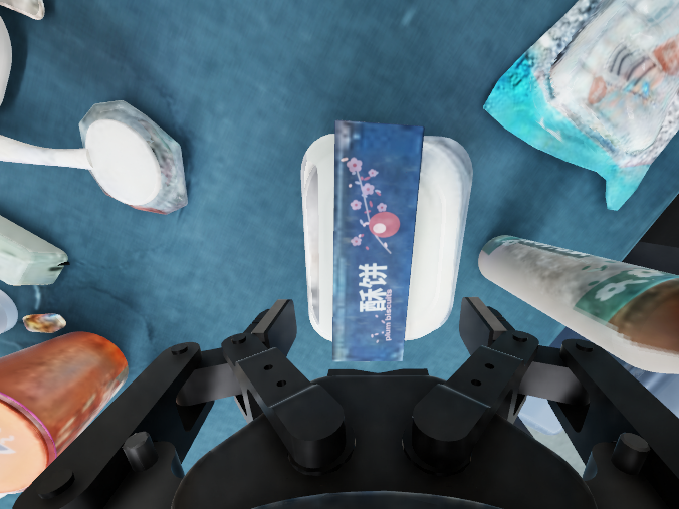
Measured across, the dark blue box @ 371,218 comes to 5.8 cm.
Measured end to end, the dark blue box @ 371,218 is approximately 17.3 cm.
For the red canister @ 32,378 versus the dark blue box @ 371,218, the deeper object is the red canister.
